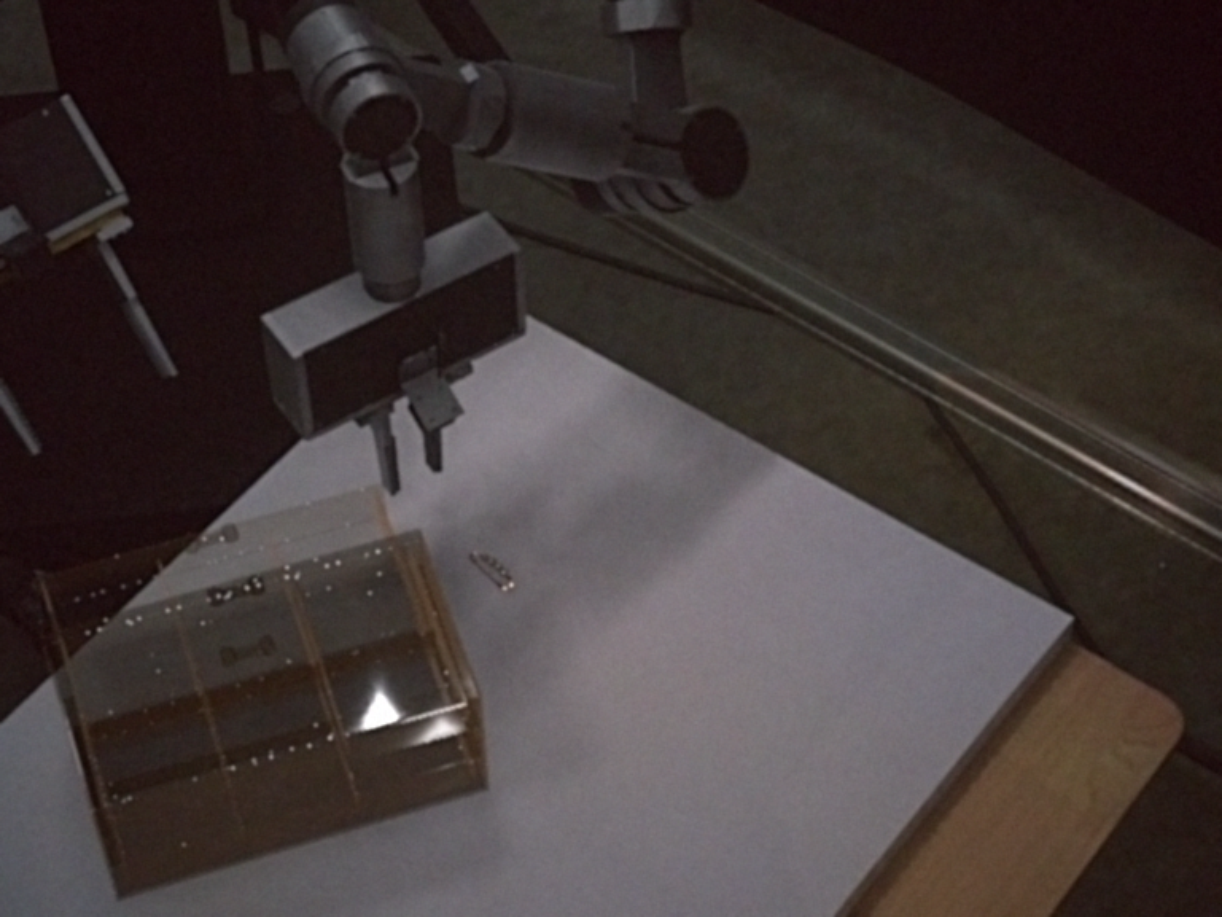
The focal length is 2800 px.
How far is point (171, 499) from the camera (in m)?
2.211
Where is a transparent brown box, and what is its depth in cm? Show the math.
Location: (228, 704)
Edges: (70, 741), (456, 630)
Size in the image = √((456 - 70)² + (741 - 630)²) = 402 px
Physical size ≈ 23.4 cm
Distance from the camera = focal length × physical size / size in the image = 2800 × 23.4 / 402 = 163.0 cm
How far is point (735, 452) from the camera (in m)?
1.891
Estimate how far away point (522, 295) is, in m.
1.746
